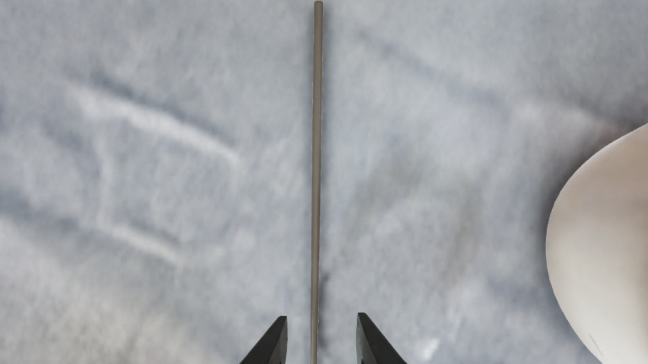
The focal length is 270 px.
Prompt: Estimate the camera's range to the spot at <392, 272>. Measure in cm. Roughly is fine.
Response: ~16 cm

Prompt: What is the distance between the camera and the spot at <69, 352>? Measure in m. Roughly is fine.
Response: ~0.16 m

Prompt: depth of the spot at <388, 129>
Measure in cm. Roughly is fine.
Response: ~17 cm

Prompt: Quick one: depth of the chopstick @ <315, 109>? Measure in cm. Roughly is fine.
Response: ~16 cm

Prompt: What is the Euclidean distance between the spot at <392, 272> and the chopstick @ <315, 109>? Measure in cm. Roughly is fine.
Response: ~11 cm

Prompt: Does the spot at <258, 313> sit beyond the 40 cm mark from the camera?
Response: No

